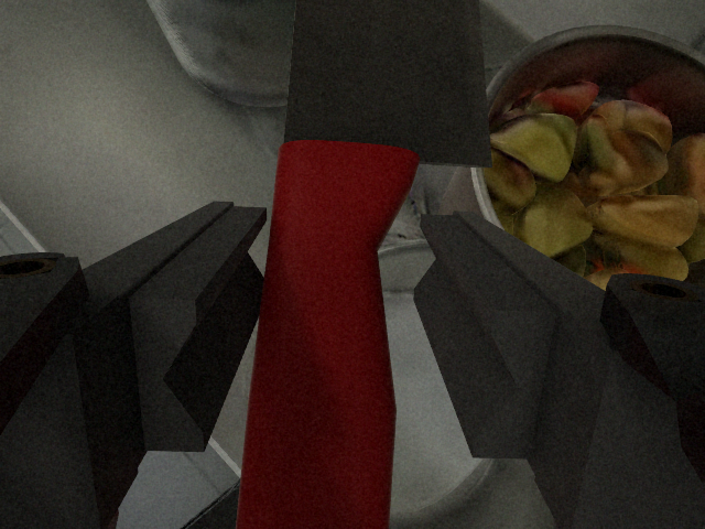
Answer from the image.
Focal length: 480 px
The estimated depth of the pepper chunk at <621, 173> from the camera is 0.191 meters.
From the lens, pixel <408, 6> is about 0.133 meters away.
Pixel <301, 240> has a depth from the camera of 0.102 meters.
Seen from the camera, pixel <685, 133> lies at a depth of 0.216 meters.
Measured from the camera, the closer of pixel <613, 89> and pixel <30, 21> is pixel <613, 89>.
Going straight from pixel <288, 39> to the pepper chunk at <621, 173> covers 0.155 meters.
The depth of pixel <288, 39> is 0.220 meters.
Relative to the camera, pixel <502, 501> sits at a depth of 0.206 meters.
